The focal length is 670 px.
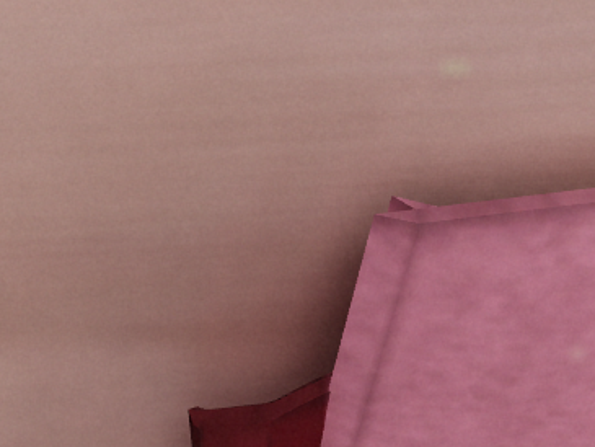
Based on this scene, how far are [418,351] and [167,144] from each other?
51 millimetres

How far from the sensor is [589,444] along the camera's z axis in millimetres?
120

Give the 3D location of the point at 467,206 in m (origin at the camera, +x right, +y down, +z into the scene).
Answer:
(0.024, -0.002, 0.096)

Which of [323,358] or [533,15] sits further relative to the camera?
[323,358]

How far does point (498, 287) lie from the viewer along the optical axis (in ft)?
0.333

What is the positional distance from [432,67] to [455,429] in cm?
6.0

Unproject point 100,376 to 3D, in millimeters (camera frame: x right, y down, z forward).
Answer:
(-38, 29, 128)

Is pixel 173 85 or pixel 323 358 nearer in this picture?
pixel 173 85

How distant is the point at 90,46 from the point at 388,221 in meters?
0.050

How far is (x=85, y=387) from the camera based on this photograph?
130mm

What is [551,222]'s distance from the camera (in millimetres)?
97

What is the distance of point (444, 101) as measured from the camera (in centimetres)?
10.4

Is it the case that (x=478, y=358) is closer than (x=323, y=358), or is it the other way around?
(x=478, y=358)

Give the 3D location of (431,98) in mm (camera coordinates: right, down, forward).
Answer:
(21, -19, 104)

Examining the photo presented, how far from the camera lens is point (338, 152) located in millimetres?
107

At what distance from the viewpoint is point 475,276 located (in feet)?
0.328

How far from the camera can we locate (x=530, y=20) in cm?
9.9

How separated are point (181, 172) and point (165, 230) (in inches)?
0.45

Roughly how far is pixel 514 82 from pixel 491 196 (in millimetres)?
20

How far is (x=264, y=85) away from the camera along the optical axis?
0.101 meters

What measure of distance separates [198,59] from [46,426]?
0.270 feet
